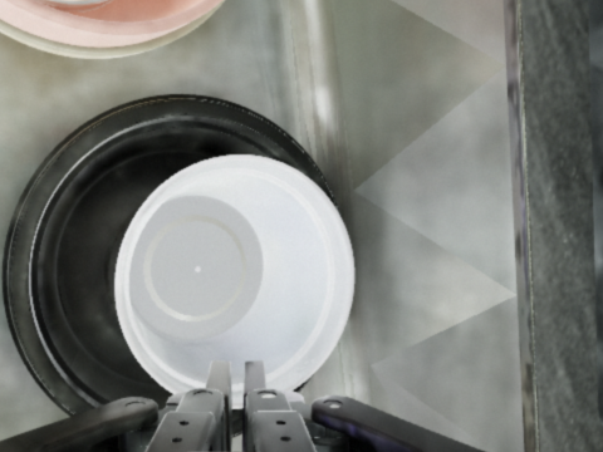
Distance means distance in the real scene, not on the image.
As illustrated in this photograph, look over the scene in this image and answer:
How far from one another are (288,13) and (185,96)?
10.1 cm

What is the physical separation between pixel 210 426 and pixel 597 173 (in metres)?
0.205

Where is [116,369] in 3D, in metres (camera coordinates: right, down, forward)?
(-0.105, 0.081, 0.292)

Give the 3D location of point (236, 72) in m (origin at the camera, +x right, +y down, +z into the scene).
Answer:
(-0.039, -0.090, 0.325)

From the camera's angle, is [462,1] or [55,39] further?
[462,1]

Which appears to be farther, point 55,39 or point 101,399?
point 101,399

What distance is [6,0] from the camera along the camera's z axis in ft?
0.580

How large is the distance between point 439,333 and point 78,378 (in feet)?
0.607

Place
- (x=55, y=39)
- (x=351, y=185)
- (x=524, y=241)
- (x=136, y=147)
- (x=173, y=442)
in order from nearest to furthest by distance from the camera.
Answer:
(x=173, y=442) → (x=55, y=39) → (x=524, y=241) → (x=136, y=147) → (x=351, y=185)

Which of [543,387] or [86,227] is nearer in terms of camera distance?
[543,387]

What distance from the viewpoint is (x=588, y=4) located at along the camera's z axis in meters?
0.243

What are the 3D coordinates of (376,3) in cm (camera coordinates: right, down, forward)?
(3.7, -11.3, 29.3)

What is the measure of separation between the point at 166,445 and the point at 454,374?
0.668ft

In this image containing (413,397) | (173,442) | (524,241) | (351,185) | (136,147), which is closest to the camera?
(173,442)

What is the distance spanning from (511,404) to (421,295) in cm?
6.9

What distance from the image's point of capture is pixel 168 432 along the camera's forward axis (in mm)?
113

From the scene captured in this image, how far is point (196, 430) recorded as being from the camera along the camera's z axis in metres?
0.115

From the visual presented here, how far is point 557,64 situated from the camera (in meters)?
0.236

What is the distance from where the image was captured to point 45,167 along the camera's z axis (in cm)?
24.0

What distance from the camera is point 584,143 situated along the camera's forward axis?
0.806 ft

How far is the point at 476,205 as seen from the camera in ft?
0.831

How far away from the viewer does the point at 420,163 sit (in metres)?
0.281

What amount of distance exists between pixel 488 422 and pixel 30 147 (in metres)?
0.268
